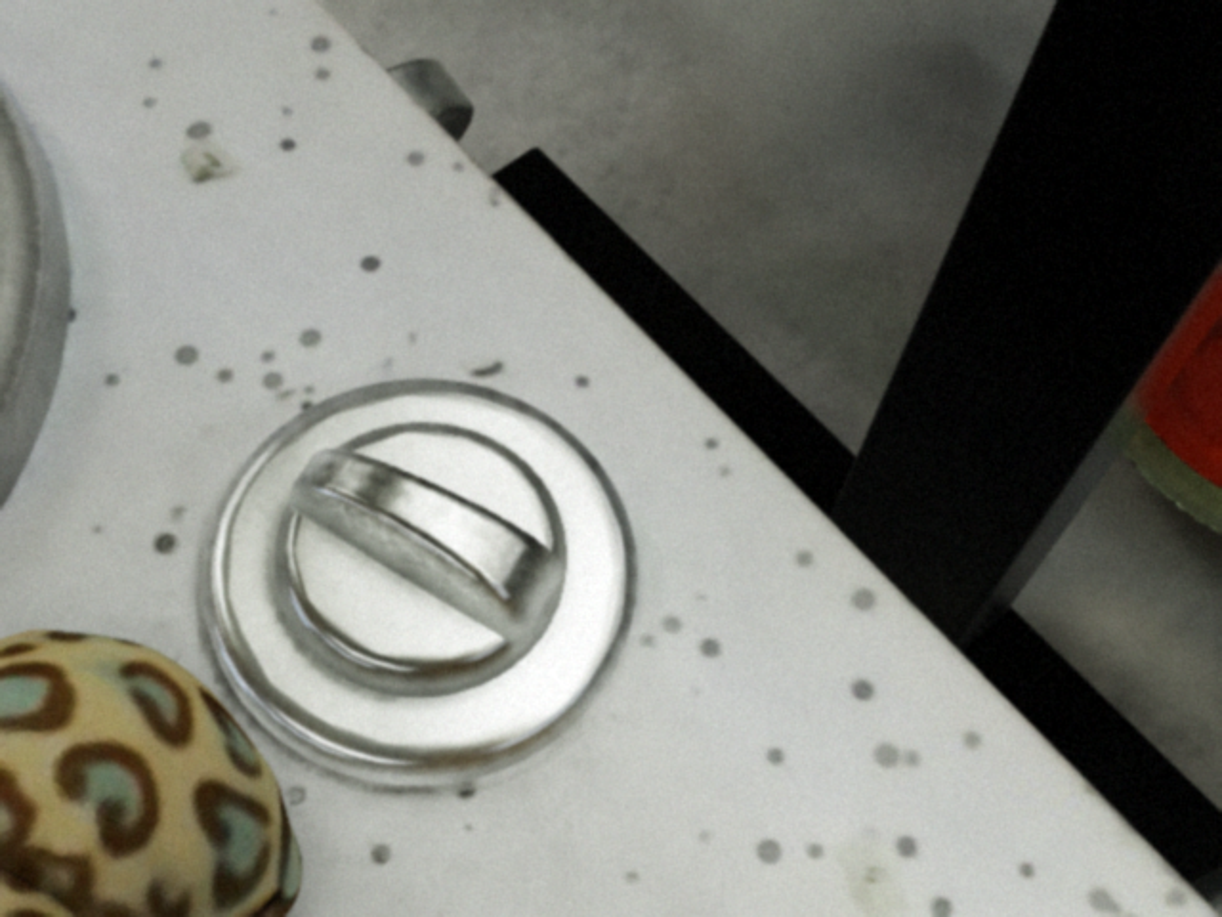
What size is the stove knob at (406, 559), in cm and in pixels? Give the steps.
True size ~ 3.5 cm
Opposite edges: (274, 559), (567, 559)
Size in the image = 567 - 274 = 293 px
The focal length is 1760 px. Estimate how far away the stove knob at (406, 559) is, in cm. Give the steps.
Distance = focal length * true size / size in the image = 1760 * 3.5 / 293 = 21.0 cm
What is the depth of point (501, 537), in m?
0.204
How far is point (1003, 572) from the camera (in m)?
0.688
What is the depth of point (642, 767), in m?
0.213
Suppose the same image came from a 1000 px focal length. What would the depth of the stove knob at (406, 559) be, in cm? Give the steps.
Distance = focal length * true size / size in the image = 1000 * 3.5 / 293 = 11.9 cm
